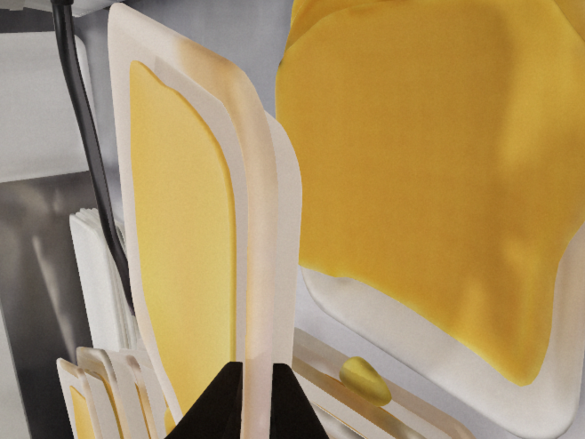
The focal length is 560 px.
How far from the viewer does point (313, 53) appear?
0.213 meters

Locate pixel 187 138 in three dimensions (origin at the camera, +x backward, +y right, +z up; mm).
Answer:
(-134, -25, 19)

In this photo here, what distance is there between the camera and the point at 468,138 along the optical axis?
0.549ft

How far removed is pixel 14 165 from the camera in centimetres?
56.6

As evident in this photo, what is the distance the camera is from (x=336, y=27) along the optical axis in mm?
198

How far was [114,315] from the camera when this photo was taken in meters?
0.513

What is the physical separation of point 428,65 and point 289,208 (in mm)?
96

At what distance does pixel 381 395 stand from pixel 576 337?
89mm

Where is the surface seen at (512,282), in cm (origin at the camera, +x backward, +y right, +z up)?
(-15.9, 6.2, -1.8)

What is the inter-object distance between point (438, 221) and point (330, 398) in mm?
109

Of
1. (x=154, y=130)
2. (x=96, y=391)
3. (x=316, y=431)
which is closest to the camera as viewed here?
(x=316, y=431)

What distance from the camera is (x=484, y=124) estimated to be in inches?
6.34

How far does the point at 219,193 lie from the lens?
0.120 m

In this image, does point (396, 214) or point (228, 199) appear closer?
point (228, 199)

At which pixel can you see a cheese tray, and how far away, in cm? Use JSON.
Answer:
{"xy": [86, 420], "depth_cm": 38.4}

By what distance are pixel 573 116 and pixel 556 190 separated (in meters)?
0.018

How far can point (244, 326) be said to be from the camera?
14.1cm

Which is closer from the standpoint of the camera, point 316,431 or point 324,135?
point 316,431
